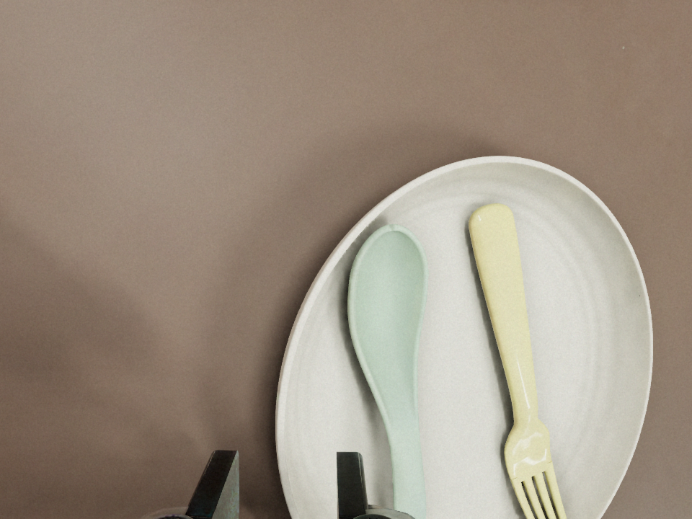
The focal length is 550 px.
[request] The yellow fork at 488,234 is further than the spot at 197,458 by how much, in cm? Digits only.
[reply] 3.5
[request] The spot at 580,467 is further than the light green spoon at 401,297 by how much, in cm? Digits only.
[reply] 5.5
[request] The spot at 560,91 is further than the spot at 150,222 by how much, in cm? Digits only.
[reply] 8.3
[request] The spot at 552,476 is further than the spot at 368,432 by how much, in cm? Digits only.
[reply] 4.0
